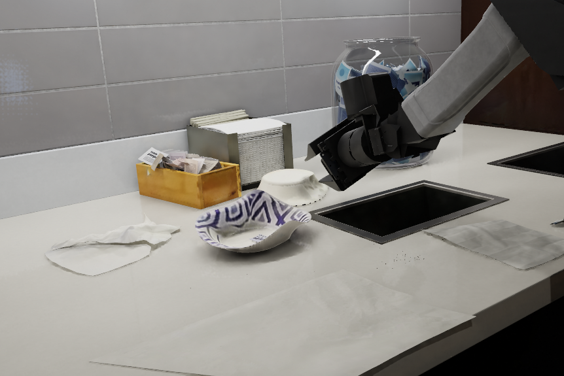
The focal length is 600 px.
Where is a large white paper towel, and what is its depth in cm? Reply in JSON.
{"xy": [341, 341], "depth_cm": 56.1}
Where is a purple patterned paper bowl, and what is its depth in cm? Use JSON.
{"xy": [242, 224], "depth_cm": 87.8}
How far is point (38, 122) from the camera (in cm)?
103.0
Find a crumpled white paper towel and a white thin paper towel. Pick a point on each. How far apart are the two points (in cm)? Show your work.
Crumpled white paper towel: pixel (77, 257), depth ≈ 79.9 cm
White thin paper towel: pixel (521, 250), depth ≈ 75.2 cm
Difference in the image plane ≈ 57.8 cm
Depth difference = 79.9 − 75.2 = 4.7 cm
Straight-line distance = √(difference in the image plane² + depth difference²) = √(57.8² + 4.7²) = 58.0 cm
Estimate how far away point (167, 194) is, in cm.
105.7
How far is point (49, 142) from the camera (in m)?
1.047
